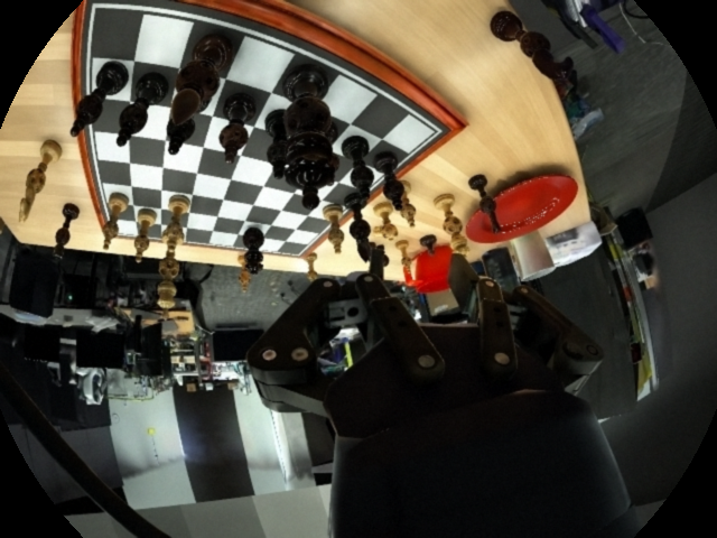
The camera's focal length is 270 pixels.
Is the black pawn seen at (x=383, y=161) at a distance of less than 0.1 m from the tips of the gripper fingers?
no
Is the spot at pixel (x=261, y=254) at a distance of less than 0.31 m from the tips of the gripper fingers?
yes
Is the spot at pixel (x=484, y=101) at a distance of less than 0.37 m from the tips of the gripper fingers?
yes
